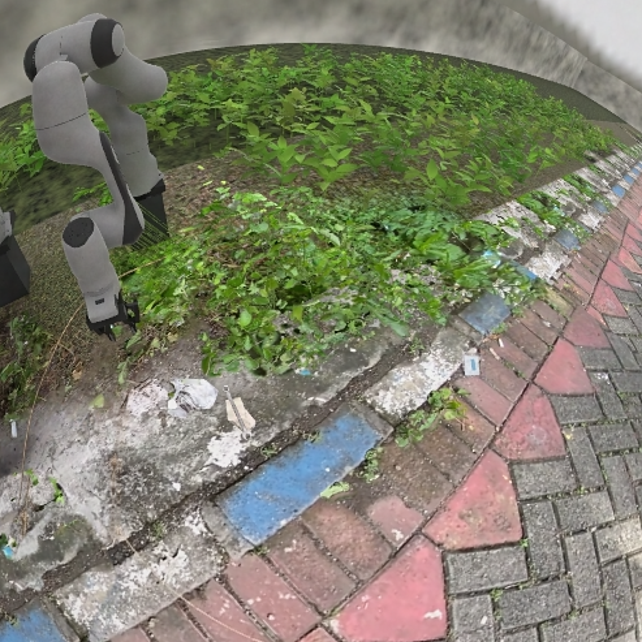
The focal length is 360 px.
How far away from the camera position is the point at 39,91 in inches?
15.42

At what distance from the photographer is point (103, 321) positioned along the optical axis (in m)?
0.663

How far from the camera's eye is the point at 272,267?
0.938 m

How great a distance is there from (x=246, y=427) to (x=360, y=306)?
46.9 cm

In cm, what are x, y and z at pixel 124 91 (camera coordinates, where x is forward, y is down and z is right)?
(69.0, -56.9, -51.6)

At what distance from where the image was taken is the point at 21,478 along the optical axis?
0.610m

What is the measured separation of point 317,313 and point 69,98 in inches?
31.55

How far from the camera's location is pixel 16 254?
2.900ft

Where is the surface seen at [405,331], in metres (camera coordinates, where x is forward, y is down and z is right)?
(1.006, 0.030, 0.241)

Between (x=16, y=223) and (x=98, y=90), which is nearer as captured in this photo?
(x=98, y=90)

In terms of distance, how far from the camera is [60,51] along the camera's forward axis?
400mm

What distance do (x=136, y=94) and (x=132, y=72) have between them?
7.1cm

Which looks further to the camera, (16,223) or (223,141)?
(223,141)

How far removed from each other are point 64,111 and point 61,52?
0.429 ft

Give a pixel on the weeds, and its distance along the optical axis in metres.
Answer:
(172,289), 0.928 metres

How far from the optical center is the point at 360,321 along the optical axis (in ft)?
3.288

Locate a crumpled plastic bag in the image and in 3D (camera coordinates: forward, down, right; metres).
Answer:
[190,399], at (0.811, 0.185, -0.314)

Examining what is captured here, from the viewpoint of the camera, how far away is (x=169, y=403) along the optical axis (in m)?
0.810

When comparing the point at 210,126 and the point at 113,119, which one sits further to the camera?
the point at 210,126
